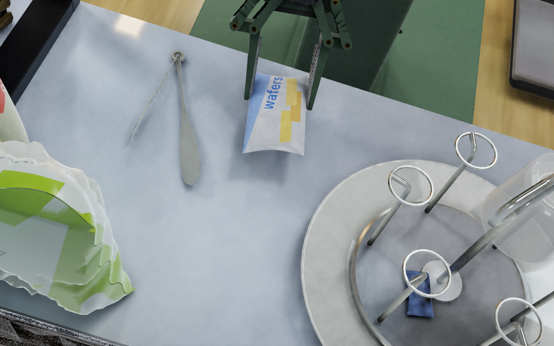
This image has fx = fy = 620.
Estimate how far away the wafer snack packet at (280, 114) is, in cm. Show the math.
True size ≈ 6.2 cm
Endpoints: (248, 113), (305, 115)
Apparent size = √((305 - 248)² + (115 - 113)²) = 57 px
Distance from the camera = focal length × true size / apparent size = 620 × 6.2 / 57 = 67.4 cm
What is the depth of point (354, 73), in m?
1.07
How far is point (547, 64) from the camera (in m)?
1.59
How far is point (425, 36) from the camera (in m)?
1.23
